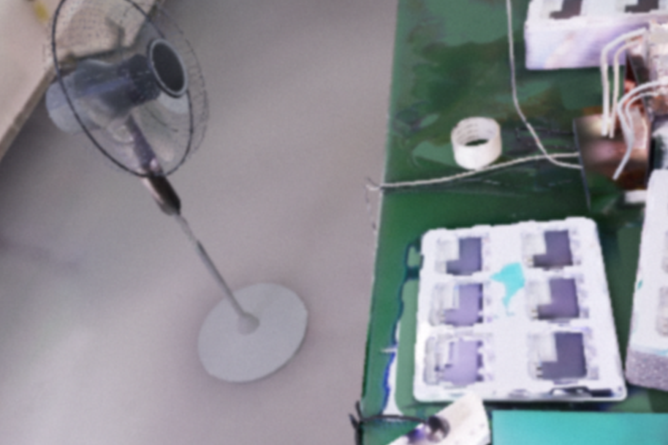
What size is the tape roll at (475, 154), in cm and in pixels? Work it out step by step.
Physical size ≈ 8.6 cm
Edge pixels: (452, 145), (500, 140)
Size in the image = sqrt((500 - 452)^2 + (145 - 140)^2) = 48 px
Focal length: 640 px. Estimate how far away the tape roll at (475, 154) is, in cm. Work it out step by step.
Distance from the camera = focal length * physical size / size in the image = 640 * 8.6 / 48 = 114.7 cm
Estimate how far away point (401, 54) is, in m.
1.554
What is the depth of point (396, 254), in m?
1.146
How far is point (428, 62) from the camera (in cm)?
150.0
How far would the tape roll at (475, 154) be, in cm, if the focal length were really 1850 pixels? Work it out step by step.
Distance from the camera = focal length * physical size / size in the image = 1850 * 8.6 / 48 = 331.5 cm
